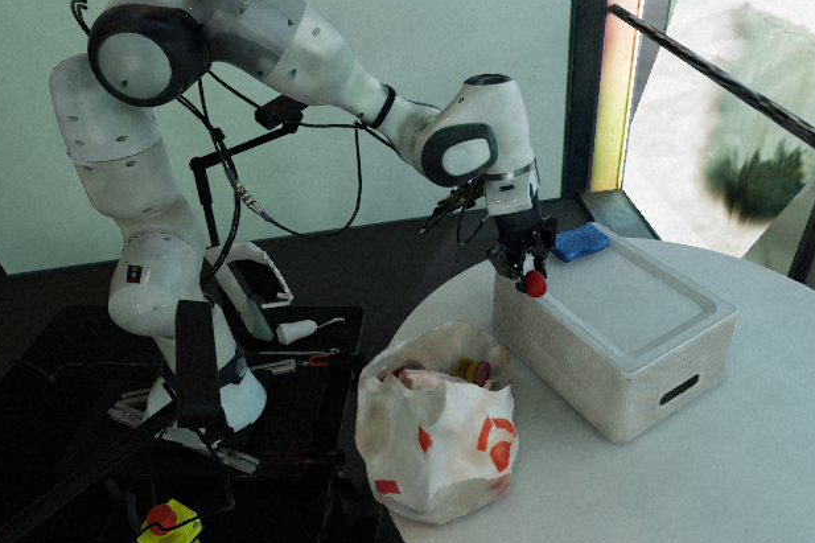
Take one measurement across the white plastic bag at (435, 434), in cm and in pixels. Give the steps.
True size ≈ 32.3 cm
Edges: (428, 330), (442, 522)
Size in the image = √((442 - 428)² + (522 - 330)²) = 193 px
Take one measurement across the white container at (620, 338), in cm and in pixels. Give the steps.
True size ≈ 31.6 cm
Edges: (551, 387), (665, 263)
Size in the image = √((665 - 551)² + (387 - 263)²) = 168 px
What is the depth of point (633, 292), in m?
1.050
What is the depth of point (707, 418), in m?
1.003
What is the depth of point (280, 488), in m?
0.970
